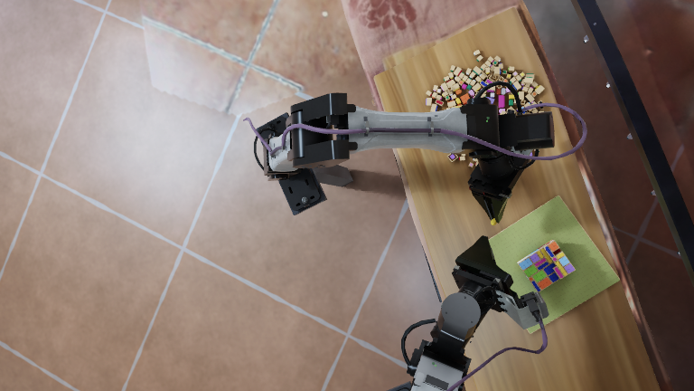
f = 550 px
(1) For this image, determine the depth of pixel (x=145, y=190).
1. 23 feet
2. 12 feet
3. 6 feet
Solution: 3
(2) Out of pixel (x=152, y=139) and pixel (x=571, y=223), which one is the farther away?
1. pixel (x=152, y=139)
2. pixel (x=571, y=223)
Solution: 1
(3) please estimate depth for pixel (x=380, y=231)
1. 5 feet
2. 10 feet
Solution: 1
